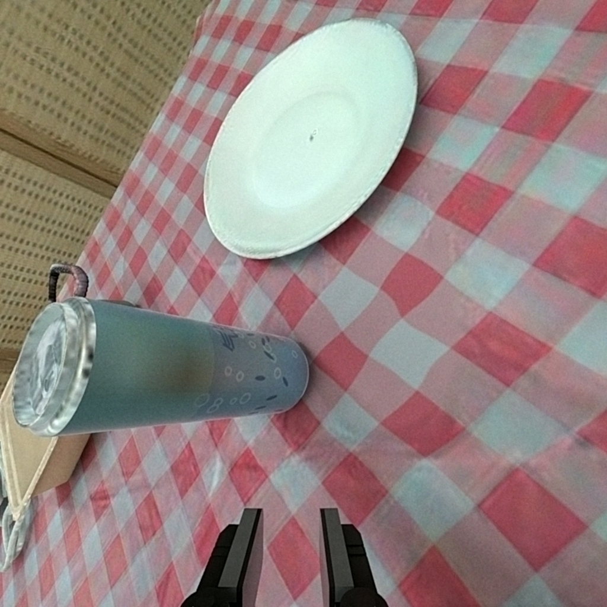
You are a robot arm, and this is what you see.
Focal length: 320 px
Guess how far the dark grey teapot seen at 65,268 is from the lens.

320 millimeters

What is the depth value of the white round plate seen at 300,139?

277 millimeters

Distance to the spot at 163,22 exceeds distance to the spot at 481,31 by how much?

460 millimeters

Now find how far the blue grey cylinder seen at 184,377 is from the dark grey teapot seen at 65,268.

265 millimeters

Under 90 millimeters from the camera, the blue grey cylinder seen at 184,377? Write 1 for yes and 0 for no.

0

